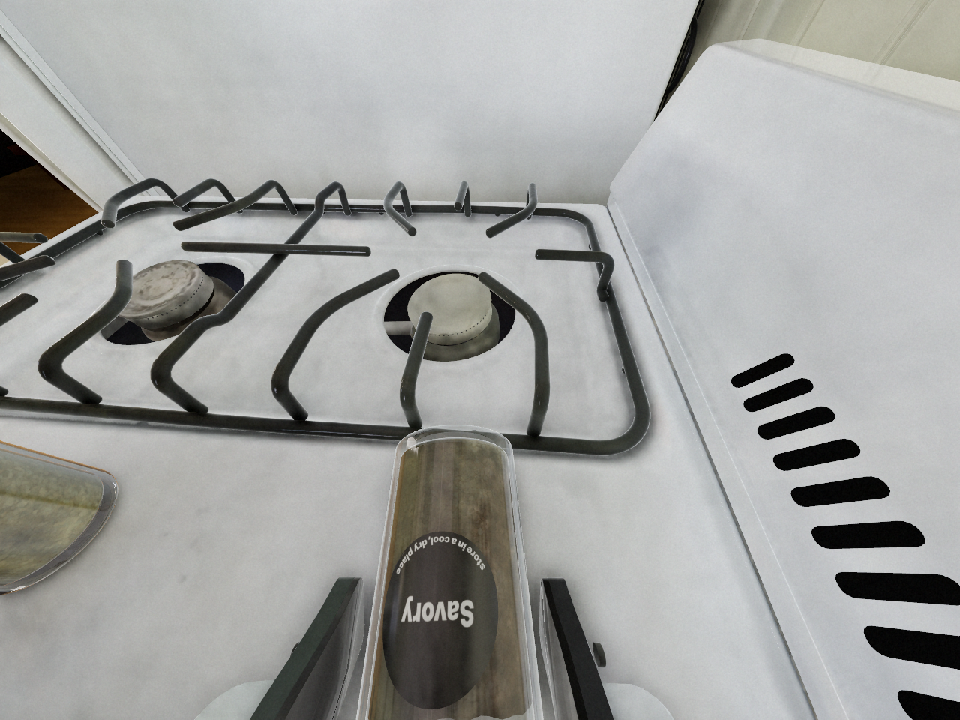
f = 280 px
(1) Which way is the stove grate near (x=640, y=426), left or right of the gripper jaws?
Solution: right
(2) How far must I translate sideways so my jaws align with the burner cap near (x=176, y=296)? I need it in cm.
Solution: Close to 21.8 centimetres to the left.
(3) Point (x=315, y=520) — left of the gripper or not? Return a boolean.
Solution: True
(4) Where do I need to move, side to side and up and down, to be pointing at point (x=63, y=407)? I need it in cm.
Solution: That's 20.4 centimetres to the left and 4.8 centimetres up.
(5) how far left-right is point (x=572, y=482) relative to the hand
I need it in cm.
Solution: It comes to 4.8 centimetres to the right.
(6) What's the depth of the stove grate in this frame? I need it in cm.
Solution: It's about 13.3 centimetres away.
